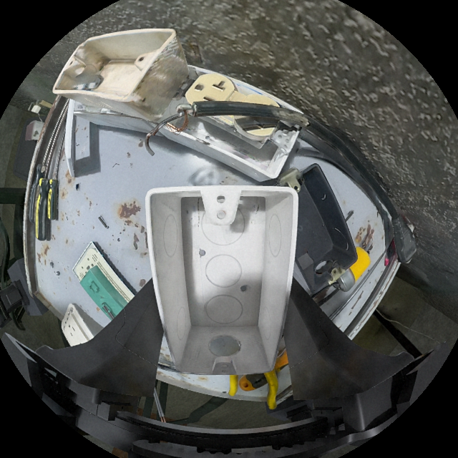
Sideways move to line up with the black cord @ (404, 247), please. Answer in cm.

Best guess: 21.0 centimetres right.

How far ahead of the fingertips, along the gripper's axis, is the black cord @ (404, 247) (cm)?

About 3.0 centimetres.

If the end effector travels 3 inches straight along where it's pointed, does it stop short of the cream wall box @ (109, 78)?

Yes.

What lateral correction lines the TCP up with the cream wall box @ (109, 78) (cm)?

Estimate: 10.4 centimetres left.

